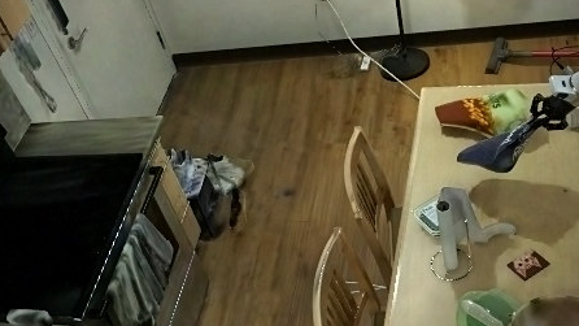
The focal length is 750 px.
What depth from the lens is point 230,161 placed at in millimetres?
4027

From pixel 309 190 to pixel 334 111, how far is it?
0.603 m

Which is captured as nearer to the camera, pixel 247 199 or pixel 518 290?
pixel 518 290

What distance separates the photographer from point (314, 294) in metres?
2.332

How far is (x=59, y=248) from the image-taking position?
268.5 cm

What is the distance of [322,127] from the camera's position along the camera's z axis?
418.2 centimetres

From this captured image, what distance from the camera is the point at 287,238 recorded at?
12.046 feet

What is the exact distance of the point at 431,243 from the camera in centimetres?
251.1

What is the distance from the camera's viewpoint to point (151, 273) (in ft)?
9.185

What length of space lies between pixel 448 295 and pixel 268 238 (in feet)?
4.817

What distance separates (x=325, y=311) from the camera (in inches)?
91.92

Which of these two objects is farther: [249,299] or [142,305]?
[249,299]

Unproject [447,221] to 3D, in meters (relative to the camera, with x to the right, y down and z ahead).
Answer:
(0.463, 0.172, 2.254)

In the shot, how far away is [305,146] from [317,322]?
1934 millimetres

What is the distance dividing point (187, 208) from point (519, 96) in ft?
5.111

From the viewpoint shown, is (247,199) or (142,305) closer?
(142,305)

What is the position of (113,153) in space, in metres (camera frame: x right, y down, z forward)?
(-0.707, -0.036, 2.999)
